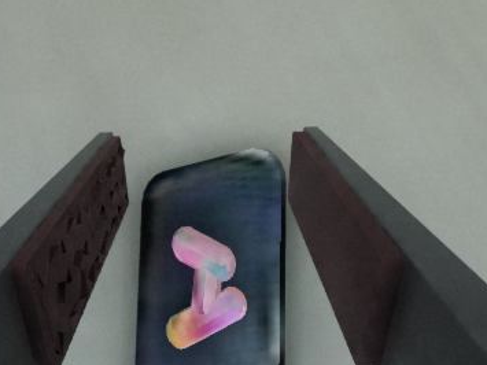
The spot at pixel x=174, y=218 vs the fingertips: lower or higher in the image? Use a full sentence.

The spot at pixel x=174, y=218 is lower in the image.

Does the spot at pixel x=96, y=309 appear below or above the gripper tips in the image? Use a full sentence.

The spot at pixel x=96, y=309 appears below the gripper tips in the image.

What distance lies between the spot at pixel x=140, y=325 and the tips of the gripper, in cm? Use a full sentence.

Measured at the fingertips, my distance to the spot at pixel x=140, y=325 is 7 cm.

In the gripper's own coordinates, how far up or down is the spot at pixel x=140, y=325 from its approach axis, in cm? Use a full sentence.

The up/down offset of the spot at pixel x=140, y=325 from the tool axis, in the end effector's frame, is 7 cm down.

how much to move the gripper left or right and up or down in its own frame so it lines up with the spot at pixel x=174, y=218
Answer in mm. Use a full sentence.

The in-plane displacement from the gripper axis to the spot at pixel x=174, y=218 amounts to 13 mm left and 36 mm down.

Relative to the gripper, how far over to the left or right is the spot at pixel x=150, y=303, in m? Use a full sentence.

The lateral move that lines the hand up with the spot at pixel x=150, y=303 is 0.02 m left.

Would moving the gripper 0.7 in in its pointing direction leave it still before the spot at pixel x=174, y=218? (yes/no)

yes

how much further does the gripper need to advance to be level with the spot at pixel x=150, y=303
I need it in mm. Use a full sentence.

For the fingertips to be even with the spot at pixel x=150, y=303, the arm must advance 17 mm.

